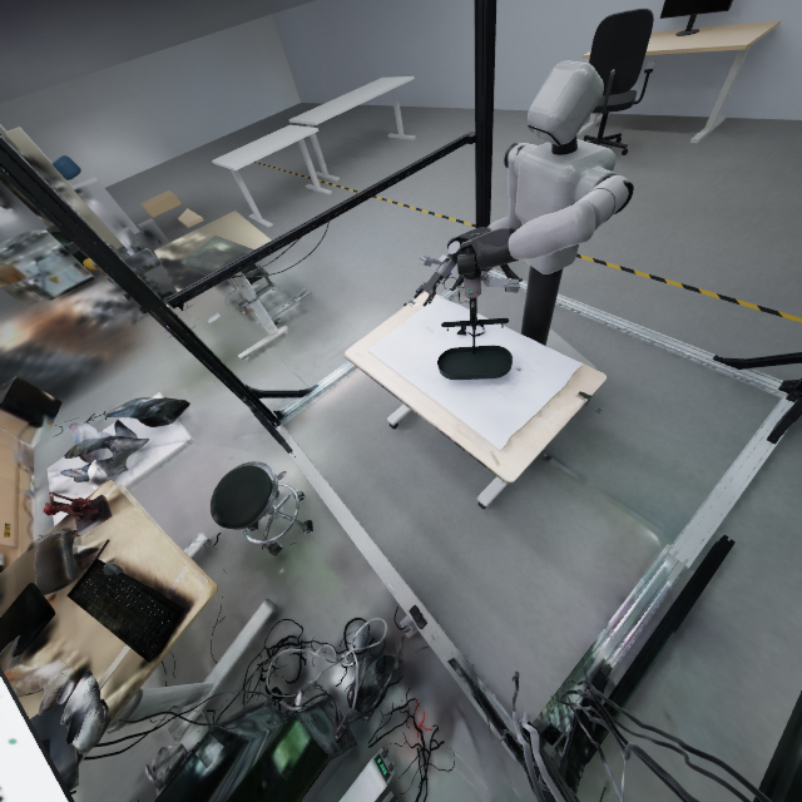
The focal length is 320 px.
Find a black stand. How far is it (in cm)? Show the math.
Location: (491, 365)
Opposite edges: (441, 354), (510, 354)
Apparent span = 510 - 441 = 69 px
Actual span ~ 28.5 cm
Distance from the camera = focal length * actual span / apparent span = 320 * 28.5 / 69 = 132.2 cm
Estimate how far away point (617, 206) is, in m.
0.839
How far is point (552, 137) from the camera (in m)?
0.899
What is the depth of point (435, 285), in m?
1.455
